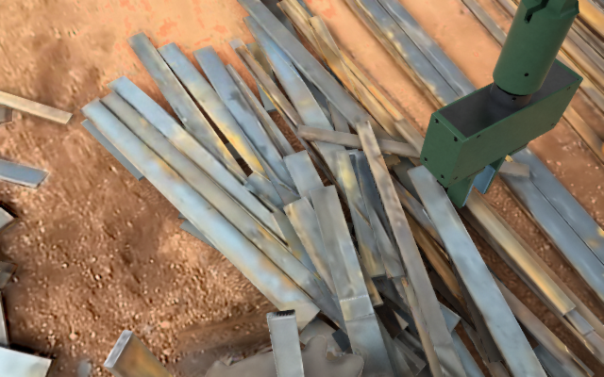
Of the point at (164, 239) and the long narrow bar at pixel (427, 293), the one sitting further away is the point at (164, 239).
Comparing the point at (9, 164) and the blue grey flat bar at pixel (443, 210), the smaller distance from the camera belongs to the blue grey flat bar at pixel (443, 210).
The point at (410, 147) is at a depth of 64.7cm.
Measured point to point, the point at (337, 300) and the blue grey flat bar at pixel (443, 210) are 17.1cm apart.
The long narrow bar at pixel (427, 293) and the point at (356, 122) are 25.2cm apart.
